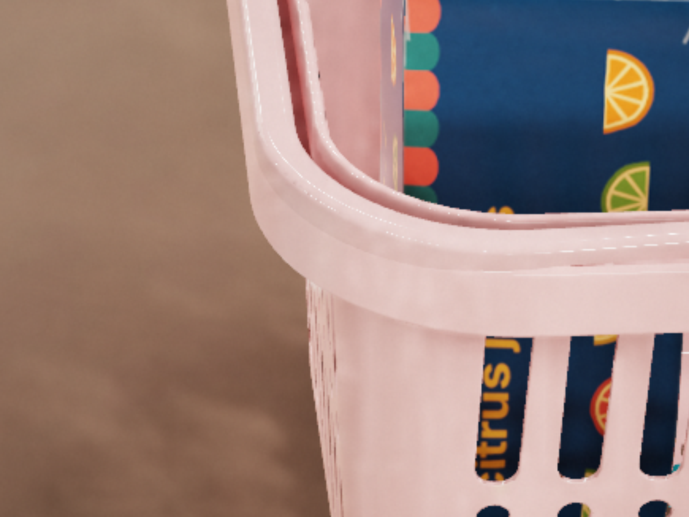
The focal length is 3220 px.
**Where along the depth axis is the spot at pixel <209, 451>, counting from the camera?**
I'd say 81 centimeters.

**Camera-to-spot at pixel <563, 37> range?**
Roughly 65 centimeters.

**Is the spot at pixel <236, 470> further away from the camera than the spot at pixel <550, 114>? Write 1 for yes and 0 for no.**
1

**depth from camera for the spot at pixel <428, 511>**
The depth is 67 centimeters.

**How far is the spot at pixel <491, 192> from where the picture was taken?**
Its depth is about 66 centimeters.

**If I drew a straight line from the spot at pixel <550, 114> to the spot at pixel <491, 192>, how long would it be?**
Around 2 centimeters, point to point.

